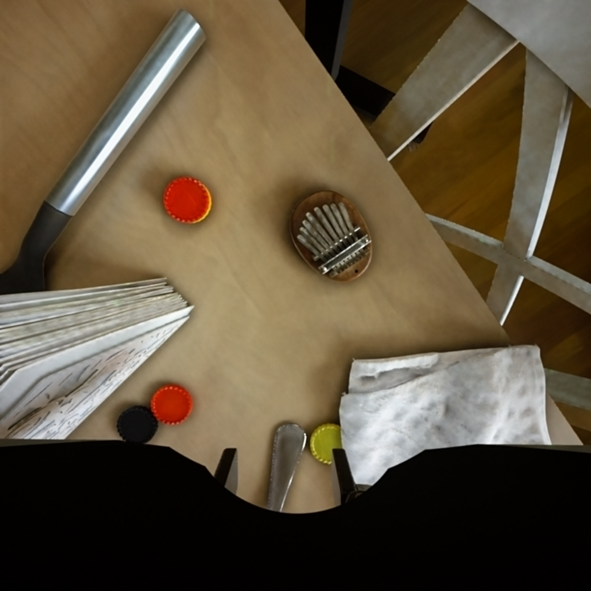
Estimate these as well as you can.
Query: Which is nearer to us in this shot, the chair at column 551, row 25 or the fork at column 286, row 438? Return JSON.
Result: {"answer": "chair"}
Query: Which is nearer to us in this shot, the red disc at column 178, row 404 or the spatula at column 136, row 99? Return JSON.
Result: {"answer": "spatula"}
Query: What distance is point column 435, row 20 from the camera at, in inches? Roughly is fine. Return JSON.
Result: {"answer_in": 37}
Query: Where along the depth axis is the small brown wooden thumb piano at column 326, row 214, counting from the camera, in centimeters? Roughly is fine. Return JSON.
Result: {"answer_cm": 24}
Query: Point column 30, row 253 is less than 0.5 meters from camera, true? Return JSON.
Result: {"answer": true}
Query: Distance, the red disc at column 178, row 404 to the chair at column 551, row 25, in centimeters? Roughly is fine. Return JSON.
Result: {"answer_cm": 32}
